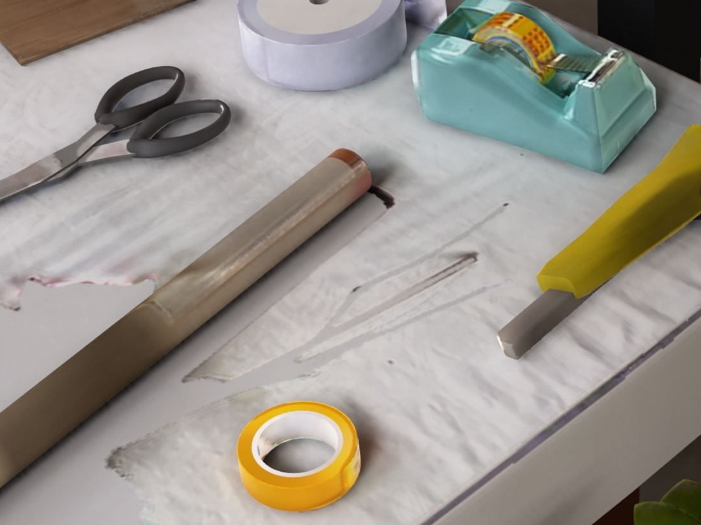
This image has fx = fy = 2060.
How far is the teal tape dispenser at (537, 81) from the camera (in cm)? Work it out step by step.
True span ≈ 11.2 cm
Edge pixels: (420, 44), (650, 117)
Span in the image = √((650 − 420)² + (117 − 44)²) = 241 px
Distance = focal length × true span ÷ span in the image = 2060 × 11.2 ÷ 241 = 95.7 cm
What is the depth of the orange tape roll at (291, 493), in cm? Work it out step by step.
True span ≈ 4.7 cm
Edge pixels: (239, 464), (359, 447)
Span in the image = √((359 − 239)² + (464 − 447)²) = 121 px
Distance = focal length × true span ÷ span in the image = 2060 × 4.7 ÷ 121 = 80.0 cm
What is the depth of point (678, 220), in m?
0.887
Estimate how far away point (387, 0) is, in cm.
101.5
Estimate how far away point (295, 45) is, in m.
0.995
